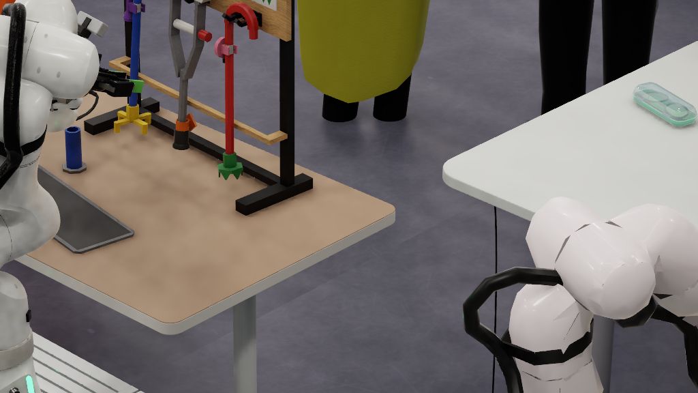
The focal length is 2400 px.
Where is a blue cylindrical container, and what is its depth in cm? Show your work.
Location: (73, 142)
Edges: (74, 126), (74, 173)
Apparent size = 173 − 126 = 47 px
Physical size ≈ 9.2 cm
Depth = focal length × physical size ÷ apparent size = 2400 × 9.2 ÷ 47 = 469.8 cm
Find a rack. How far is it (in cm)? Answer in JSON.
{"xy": [276, 22], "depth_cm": 440.5}
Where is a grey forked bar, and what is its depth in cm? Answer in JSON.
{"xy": [174, 11], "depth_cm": 456.3}
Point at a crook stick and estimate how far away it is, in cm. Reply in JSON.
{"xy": [228, 134], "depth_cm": 452.3}
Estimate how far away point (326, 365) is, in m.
5.750
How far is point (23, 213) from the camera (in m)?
3.932
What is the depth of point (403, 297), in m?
6.040
